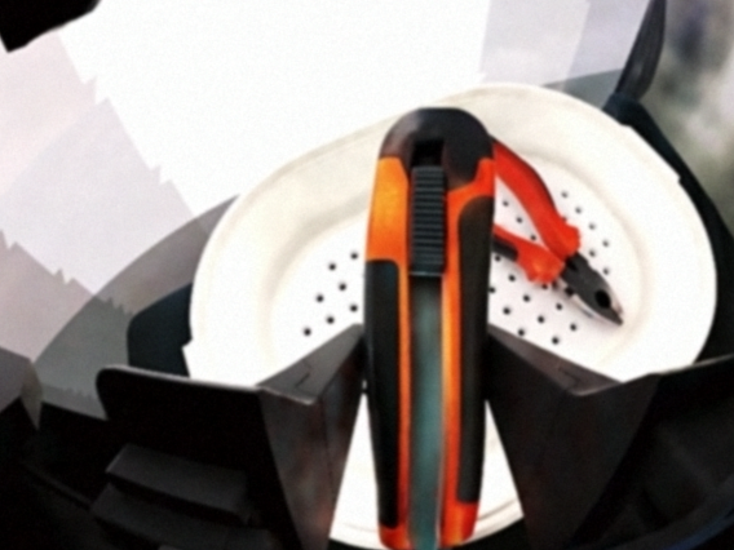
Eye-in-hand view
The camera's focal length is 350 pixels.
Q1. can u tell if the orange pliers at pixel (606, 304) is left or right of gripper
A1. right

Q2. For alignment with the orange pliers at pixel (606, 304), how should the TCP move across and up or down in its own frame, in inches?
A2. right by 5.0 / down by 0.8

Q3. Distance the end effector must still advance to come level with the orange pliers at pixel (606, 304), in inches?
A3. 2.8

